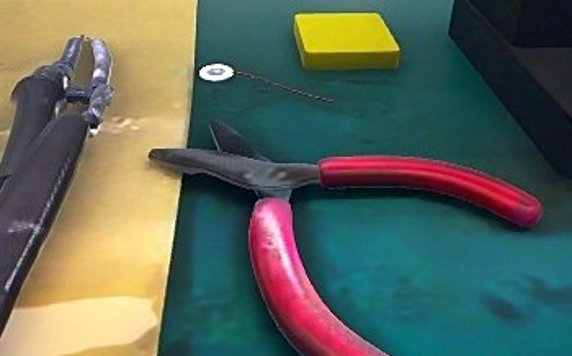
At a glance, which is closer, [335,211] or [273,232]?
[273,232]

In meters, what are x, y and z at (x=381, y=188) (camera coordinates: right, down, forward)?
(0.036, 0.004, 0.217)

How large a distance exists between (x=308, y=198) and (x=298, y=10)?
17.5 centimetres

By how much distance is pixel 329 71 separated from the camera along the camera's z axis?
289mm

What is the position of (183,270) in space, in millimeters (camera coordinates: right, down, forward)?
(-31, 28, 186)

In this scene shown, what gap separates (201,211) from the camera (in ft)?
0.679

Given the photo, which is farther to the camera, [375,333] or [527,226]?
[527,226]

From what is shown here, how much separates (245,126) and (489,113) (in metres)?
0.111

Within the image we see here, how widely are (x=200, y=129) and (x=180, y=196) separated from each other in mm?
43

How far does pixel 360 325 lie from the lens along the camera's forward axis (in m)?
0.170

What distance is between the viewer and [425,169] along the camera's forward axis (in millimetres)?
210

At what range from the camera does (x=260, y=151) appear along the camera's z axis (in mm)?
235

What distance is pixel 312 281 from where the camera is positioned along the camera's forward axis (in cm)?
18.2

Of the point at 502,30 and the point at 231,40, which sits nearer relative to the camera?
the point at 502,30

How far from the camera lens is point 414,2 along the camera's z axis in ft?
1.199

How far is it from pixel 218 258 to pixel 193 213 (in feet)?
0.078

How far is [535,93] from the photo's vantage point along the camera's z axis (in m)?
0.235
